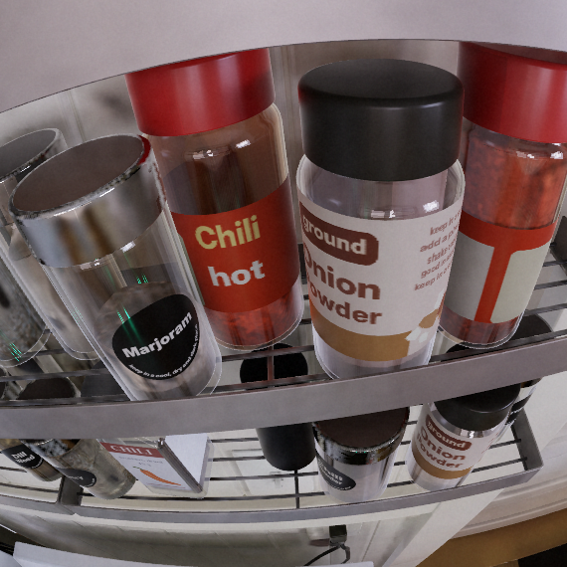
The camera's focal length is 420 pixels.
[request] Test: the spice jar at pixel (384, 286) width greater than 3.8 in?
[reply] no
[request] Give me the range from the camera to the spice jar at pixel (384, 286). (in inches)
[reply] ~4.2 in
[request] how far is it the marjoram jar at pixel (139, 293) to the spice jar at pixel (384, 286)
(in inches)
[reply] ~2.5 in
